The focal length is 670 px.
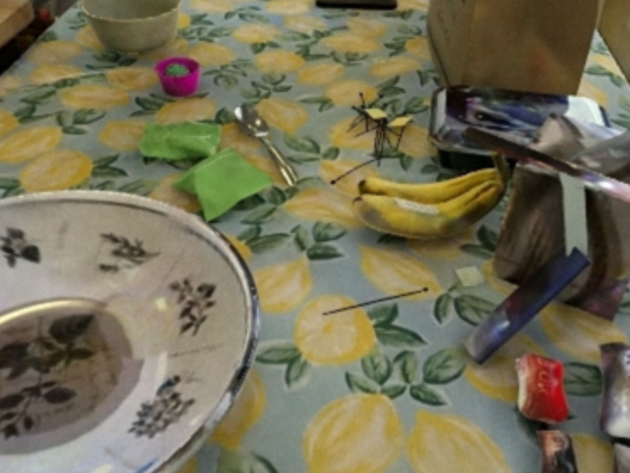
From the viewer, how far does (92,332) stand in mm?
572

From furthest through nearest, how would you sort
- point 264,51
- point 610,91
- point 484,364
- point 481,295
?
point 264,51 > point 610,91 > point 481,295 > point 484,364

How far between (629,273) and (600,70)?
553mm

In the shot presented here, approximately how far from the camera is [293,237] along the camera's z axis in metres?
0.670

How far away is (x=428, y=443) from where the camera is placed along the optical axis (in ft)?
1.650

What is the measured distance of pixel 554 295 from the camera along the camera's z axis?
0.532m

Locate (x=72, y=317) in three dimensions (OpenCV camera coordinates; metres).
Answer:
(-0.206, 0.068, 0.585)

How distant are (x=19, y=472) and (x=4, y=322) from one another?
0.151m

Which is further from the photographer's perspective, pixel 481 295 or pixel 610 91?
pixel 610 91

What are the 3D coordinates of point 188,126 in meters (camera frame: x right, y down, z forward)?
(-0.154, -0.134, 0.821)

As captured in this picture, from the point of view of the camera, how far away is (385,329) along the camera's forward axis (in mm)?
591

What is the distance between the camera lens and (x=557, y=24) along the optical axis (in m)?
0.834

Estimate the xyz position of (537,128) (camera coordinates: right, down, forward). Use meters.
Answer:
(0.257, -0.125, 0.755)

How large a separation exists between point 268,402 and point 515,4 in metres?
0.590

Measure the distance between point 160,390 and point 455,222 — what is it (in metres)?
0.325

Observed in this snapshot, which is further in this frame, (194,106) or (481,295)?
(194,106)

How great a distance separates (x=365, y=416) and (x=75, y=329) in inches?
9.94

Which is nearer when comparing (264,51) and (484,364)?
(484,364)

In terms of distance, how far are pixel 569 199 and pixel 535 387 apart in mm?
153

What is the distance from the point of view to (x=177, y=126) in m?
0.823

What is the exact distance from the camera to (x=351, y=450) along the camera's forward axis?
49.9cm

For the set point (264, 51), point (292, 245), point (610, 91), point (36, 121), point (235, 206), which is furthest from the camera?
point (264, 51)

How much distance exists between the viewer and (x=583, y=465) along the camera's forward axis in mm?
488
